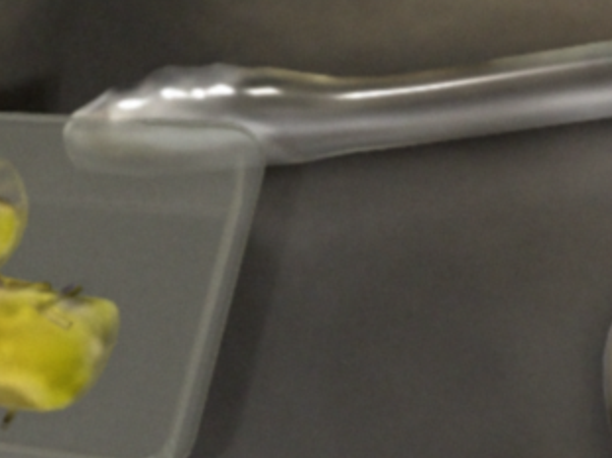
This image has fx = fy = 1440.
(1) Quick one: depth of point (483, 12) (mm)?
Solution: 426
(2) how far away is point (512, 52) from point (365, 311)
(in mm)
Solution: 92
(3) Measure point (544, 301) to point (77, 323), straight line. (in mm)
Solution: 126
